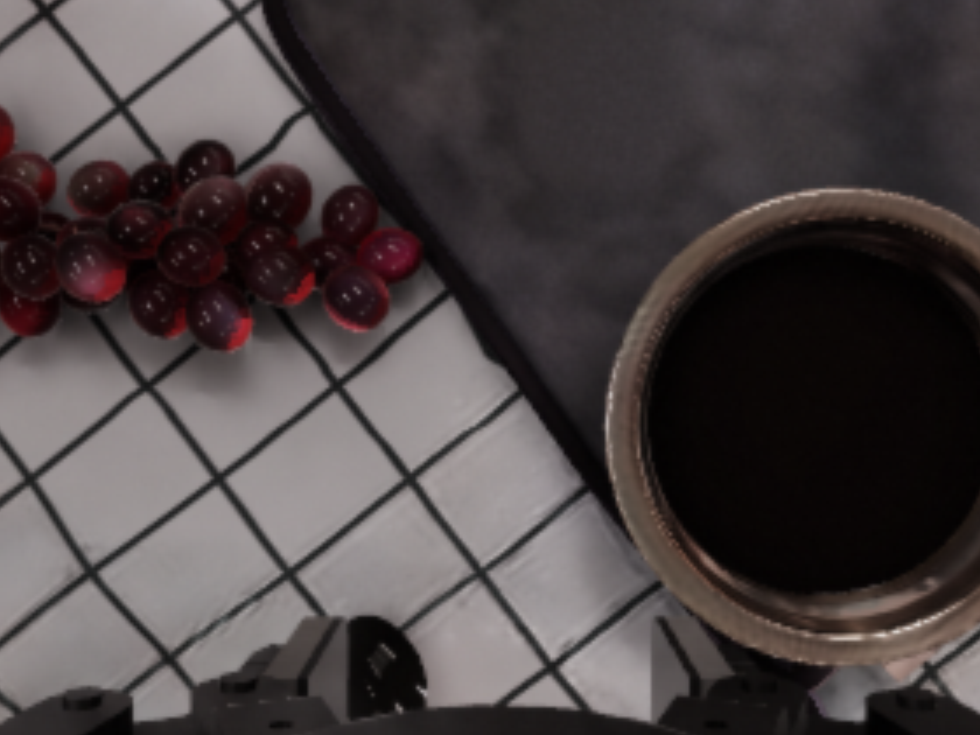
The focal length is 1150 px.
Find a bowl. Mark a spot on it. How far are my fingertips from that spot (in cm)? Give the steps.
Where the fingertips would meet: at (499, 683), depth ≈ 19.1 cm
Bowl: at (848, 463), depth ≈ 34.7 cm
Forward = object depth − fingertip depth = 34.7 − 19.1 = 15.6 cm
Right of the fingertips ≈ 10.5 cm
Down from the fingertips ≈ -1.6 cm
Distance = √(forward² + right² + down²) = √(15.6² + 10.5² + (-1.6)²) = 18.9 cm
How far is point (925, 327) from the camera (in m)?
0.347
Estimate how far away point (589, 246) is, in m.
0.361
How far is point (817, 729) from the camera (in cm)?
14.9
